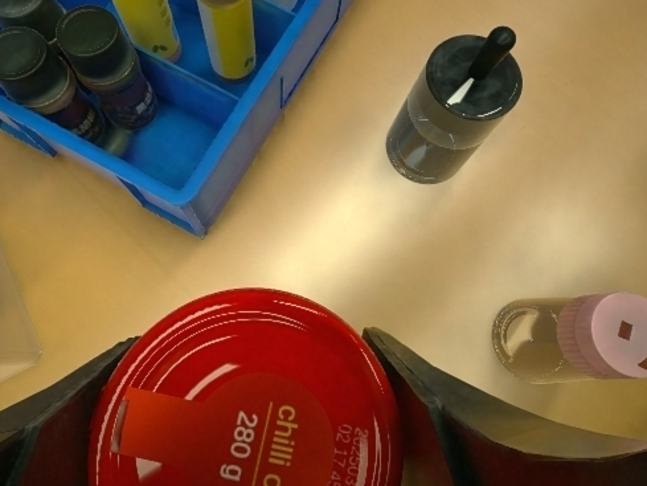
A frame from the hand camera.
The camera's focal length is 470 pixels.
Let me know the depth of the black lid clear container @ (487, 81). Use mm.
~290 millimetres

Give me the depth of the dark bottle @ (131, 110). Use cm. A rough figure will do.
~34 centimetres

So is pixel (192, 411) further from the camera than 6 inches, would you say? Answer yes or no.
no

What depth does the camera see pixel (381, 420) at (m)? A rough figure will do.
~0.10 metres

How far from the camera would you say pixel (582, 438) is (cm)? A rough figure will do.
~7 centimetres

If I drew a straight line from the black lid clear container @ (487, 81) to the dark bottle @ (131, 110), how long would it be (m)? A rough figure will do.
~0.25 metres

